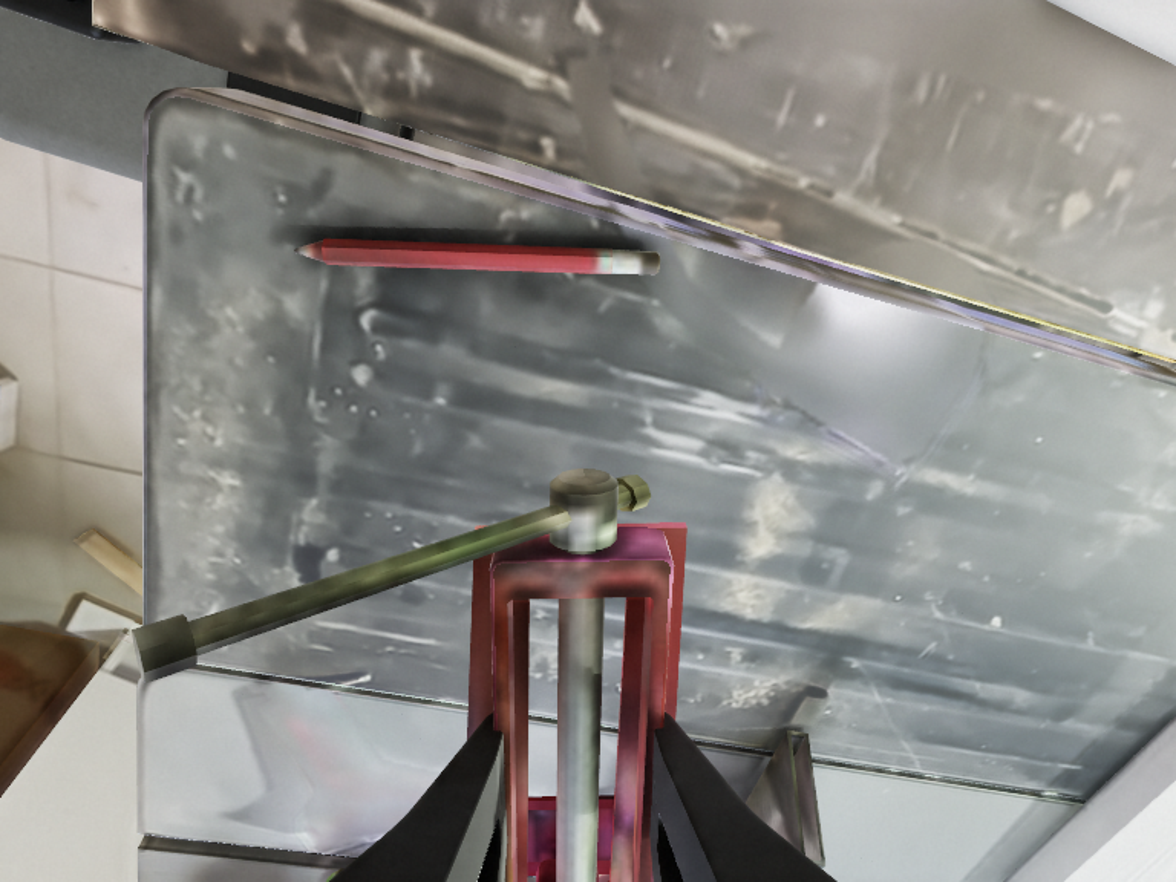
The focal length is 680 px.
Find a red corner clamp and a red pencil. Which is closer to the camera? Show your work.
Red corner clamp: pixel (571, 535), depth ≈ 8.9 cm
Red pencil: pixel (597, 265), depth ≈ 22.6 cm
Comparison: 8.9 < 22.6
Answer: red corner clamp
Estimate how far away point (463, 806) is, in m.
0.076
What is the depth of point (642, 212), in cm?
26.0
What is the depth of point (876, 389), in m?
0.264
